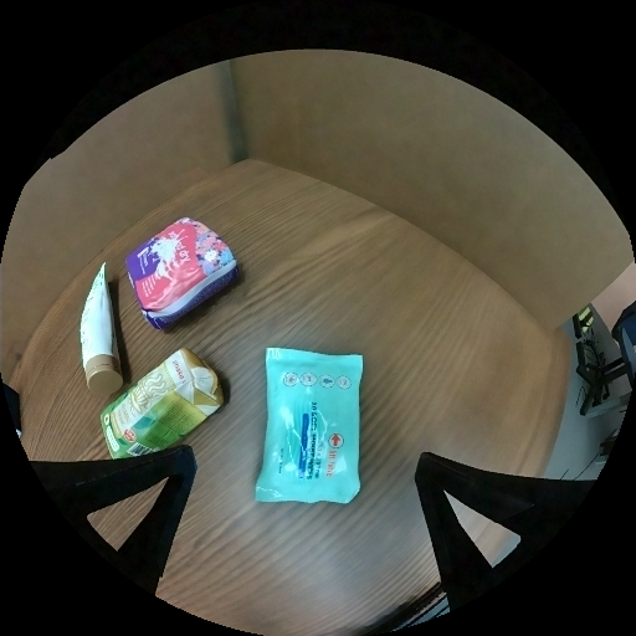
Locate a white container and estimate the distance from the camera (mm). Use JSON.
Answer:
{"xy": [104, 375], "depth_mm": 150}

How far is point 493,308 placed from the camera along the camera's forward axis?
231mm

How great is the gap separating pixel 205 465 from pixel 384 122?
439 millimetres

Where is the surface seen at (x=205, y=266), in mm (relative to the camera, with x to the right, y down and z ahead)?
(-114, -52, 201)

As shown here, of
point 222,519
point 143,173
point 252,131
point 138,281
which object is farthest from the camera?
point 252,131

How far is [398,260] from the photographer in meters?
0.264

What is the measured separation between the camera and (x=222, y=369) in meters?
0.196

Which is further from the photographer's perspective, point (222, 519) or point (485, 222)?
point (485, 222)

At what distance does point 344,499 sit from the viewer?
13.2 cm

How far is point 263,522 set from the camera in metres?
0.128

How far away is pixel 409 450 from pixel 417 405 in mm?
42

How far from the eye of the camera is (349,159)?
0.951 ft

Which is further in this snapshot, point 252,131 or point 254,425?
point 252,131

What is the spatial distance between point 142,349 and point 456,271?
413 millimetres

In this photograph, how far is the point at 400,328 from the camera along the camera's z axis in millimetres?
218

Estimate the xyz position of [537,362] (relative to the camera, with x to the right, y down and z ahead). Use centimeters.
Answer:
(29.7, 6.0, 19.1)

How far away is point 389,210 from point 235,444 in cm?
37.1

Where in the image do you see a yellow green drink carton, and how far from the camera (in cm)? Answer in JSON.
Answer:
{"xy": [185, 400], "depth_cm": 15.4}

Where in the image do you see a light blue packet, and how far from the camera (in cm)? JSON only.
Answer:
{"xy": [295, 434], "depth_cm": 14.9}

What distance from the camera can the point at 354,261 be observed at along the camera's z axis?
0.261 metres
